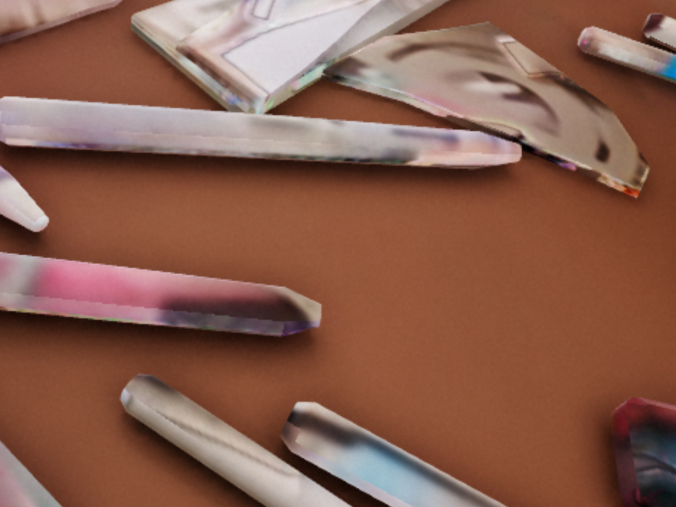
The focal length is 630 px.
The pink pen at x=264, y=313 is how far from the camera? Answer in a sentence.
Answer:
The scene depth at the pink pen at x=264, y=313 is 5.1 inches.
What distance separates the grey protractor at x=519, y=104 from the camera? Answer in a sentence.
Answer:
The grey protractor at x=519, y=104 is at a depth of 8.1 inches.
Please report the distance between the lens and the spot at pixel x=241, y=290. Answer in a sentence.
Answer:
The spot at pixel x=241, y=290 appears at a camera distance of 5.1 inches.
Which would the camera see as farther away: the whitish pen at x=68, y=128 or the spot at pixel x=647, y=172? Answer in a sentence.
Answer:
Of the pair the whitish pen at x=68, y=128 and the spot at pixel x=647, y=172, the one farther out is the spot at pixel x=647, y=172.
